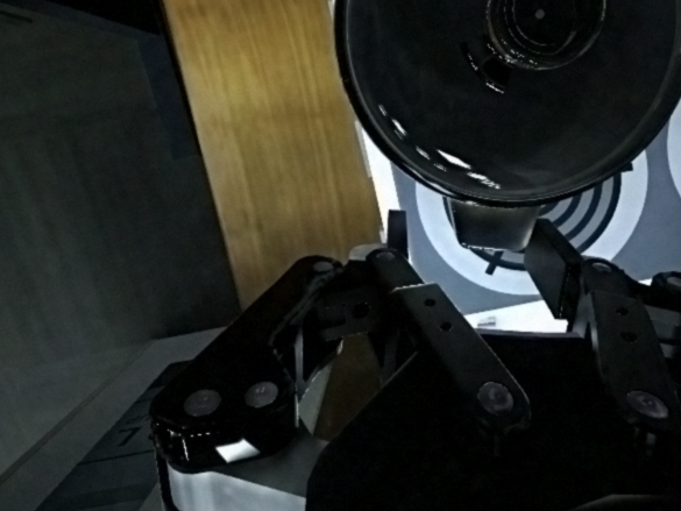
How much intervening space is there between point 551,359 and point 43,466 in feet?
3.370

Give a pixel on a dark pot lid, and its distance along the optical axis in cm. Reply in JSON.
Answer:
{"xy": [484, 14], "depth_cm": 10.5}

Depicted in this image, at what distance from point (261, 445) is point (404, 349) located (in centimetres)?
3.8

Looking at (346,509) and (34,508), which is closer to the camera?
(346,509)

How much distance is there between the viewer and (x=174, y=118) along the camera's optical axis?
963 mm

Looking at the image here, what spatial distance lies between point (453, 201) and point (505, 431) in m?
0.096

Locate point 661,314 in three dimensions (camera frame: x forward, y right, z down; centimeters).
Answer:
(10.7, 8.9, 1.6)

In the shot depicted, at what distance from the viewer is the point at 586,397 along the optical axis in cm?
7.6

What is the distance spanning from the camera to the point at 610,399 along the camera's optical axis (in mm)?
69

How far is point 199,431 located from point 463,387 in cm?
4.2

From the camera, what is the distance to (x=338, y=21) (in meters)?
0.126

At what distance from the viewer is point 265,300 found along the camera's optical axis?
0.336ft

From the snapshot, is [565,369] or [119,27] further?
[119,27]

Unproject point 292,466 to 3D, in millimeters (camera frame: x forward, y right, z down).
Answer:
(77, -6, 33)

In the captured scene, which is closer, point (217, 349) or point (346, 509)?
point (346, 509)

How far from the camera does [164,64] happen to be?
0.924m

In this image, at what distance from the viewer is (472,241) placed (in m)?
0.152

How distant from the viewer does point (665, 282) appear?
4.16 inches
